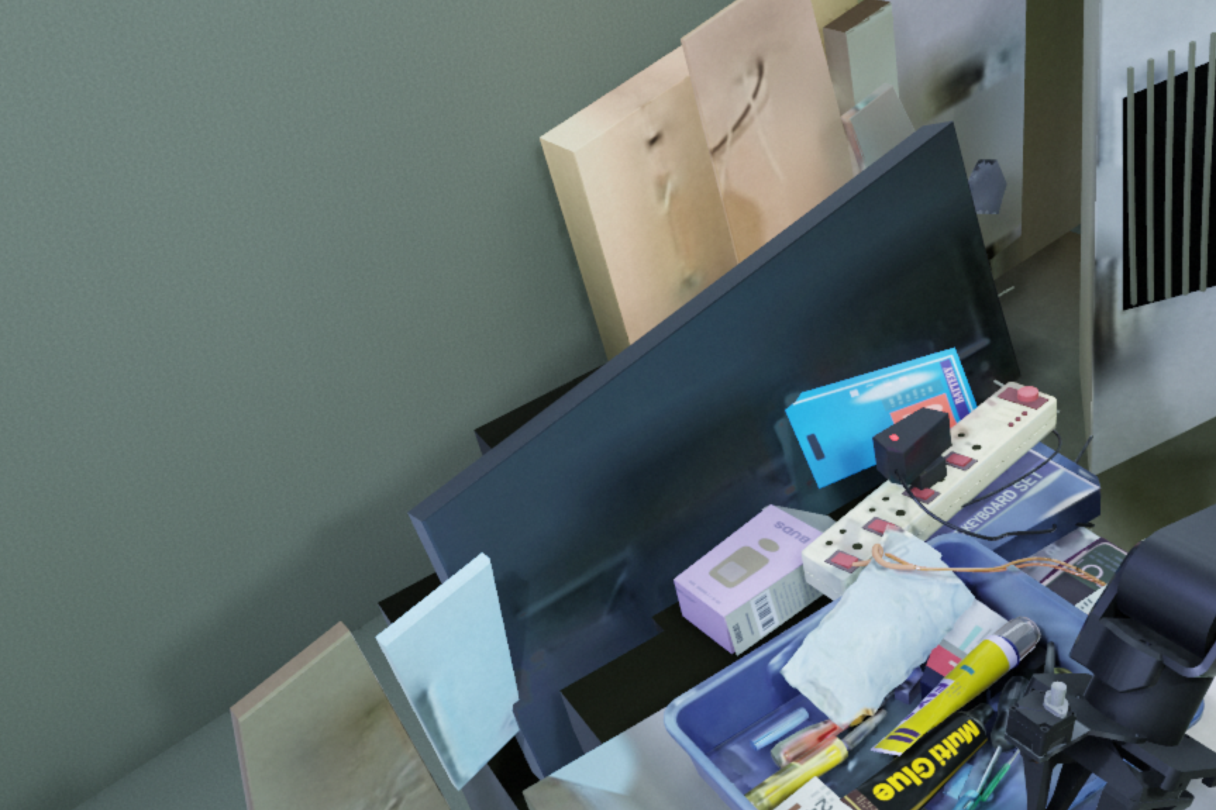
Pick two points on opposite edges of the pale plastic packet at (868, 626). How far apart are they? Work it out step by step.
Real span ≈ 7.7 cm
Edge pixels: (839, 601), (917, 667)
Span in pixels = √((917 - 839)² + (667 - 601)²) = 102 px
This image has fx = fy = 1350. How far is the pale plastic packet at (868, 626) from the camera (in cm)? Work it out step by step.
Depth = focal length · real span / span in pixels = 1350 · 7.7 / 102 = 101.9 cm
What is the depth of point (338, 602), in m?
2.451
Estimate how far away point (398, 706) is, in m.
2.333
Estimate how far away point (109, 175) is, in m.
1.888
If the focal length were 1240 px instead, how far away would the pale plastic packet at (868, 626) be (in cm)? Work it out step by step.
Depth = focal length · real span / span in pixels = 1240 · 7.7 / 102 = 93.6 cm
